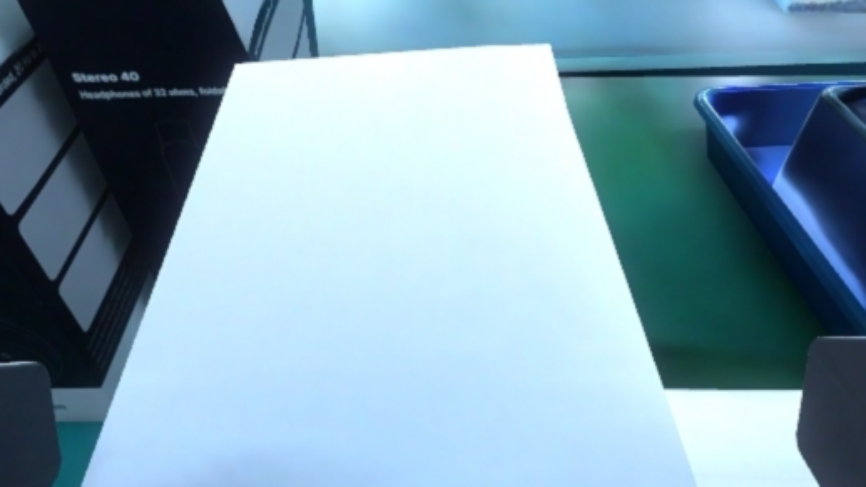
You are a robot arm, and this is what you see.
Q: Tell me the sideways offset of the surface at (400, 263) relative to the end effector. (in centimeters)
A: Best guess: 0.5 centimetres left.
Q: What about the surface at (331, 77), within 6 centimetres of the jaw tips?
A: nope
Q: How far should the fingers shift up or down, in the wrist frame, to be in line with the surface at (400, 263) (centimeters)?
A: Moving 0.7 centimetres up aligns it.
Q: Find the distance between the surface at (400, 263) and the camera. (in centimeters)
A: It's 11.0 centimetres away.
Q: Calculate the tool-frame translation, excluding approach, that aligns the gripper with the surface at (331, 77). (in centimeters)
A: Move the gripper 2.4 centimetres left and 4.0 centimetres up.
